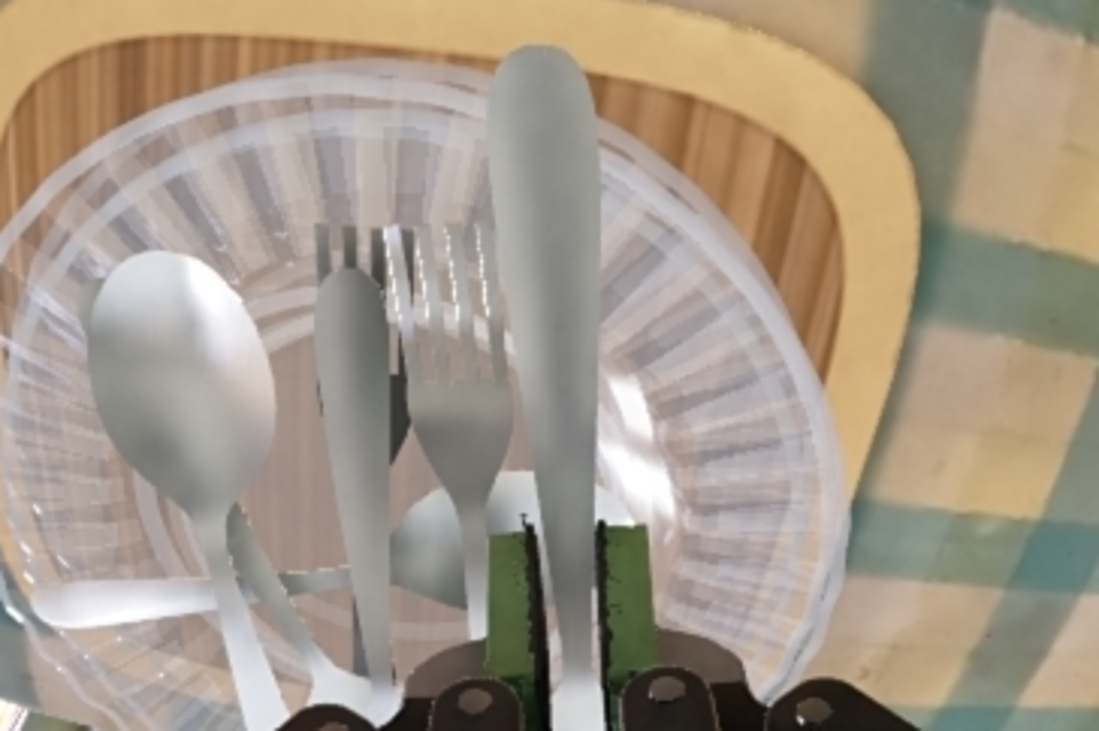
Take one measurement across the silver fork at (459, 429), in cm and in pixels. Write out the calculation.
Real size ~ 2.0 cm
Edges: (416, 435), (512, 422)
Size in pixels = sqrt((512 - 416)**2 + (435 - 422)**2) = 97 px
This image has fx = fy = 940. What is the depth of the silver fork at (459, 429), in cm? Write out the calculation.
Depth = focal length * real size / size in pixels = 940 * 2.0 / 97 = 19.4 cm
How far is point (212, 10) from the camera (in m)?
0.21
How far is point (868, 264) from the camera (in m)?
0.23
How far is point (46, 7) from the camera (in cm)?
20.6
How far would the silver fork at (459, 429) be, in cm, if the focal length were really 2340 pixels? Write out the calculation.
Depth = focal length * real size / size in pixels = 2340 * 2.0 / 97 = 48.2 cm
